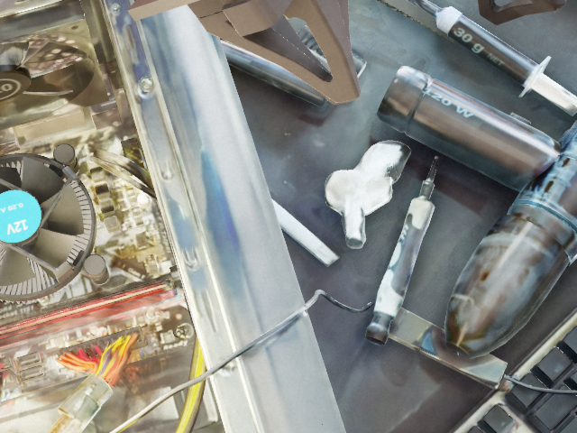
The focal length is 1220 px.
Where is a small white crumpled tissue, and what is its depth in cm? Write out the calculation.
Location: (372, 170)
Opposite edges: (336, 171), (387, 201)
Apparent size = sqrt((387 - 336)^2 + (201 - 171)^2) = 59 px
Actual size: about 4.0 cm
Depth = focal length * actual size / apparent size = 1220 * 4.0 / 59 = 82.7 cm
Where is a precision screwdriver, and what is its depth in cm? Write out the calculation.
Location: (395, 284)
Opposite edges: (374, 343), (437, 156)
Apparent size = sqrt((437 - 374)^2 + (343 - 156)^2) = 197 px
Actual size: about 13.6 cm
Depth = focal length * actual size / apparent size = 1220 * 13.6 / 197 = 84.2 cm
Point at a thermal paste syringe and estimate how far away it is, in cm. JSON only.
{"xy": [544, 85], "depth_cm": 82.9}
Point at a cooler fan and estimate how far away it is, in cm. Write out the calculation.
Location: (57, 218)
Opposite edges: (27, 153), (56, 293)
Apparent size = sqrt((56 - 27)^2 + (293 - 153)^2) = 143 px
Actual size: about 9.1 cm
Depth = focal length * actual size / apparent size = 1220 * 9.1 / 143 = 77.6 cm
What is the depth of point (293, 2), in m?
0.524
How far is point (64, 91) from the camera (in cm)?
74.1
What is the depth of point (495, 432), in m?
0.753
